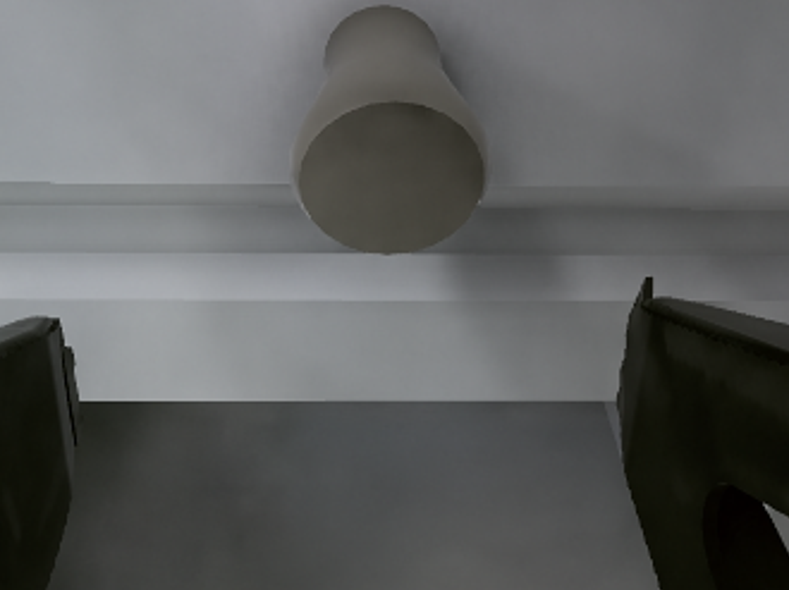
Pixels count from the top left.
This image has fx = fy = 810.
Prompt: I need to point straight at the spot at pixel x=527, y=144. How much left/right, how much up/down, in mm? Digits only. Use signs: + is right and up.
Response: 21, 12

Prompt: Must the end effector translate rightward to align with the spot at pixel x=651, y=63? Write 1 for yes and 0 for no.
Response: 1

Prompt: Along the direction of approach, how far does the spot at pixel x=651, y=63 lie ahead of the tips, in mm? Digits only.
Response: 27

Prompt: The spot at pixel x=527, y=144 — how far ahead of the fingertips along the approach axis, in mm? Digits only.
Response: 29

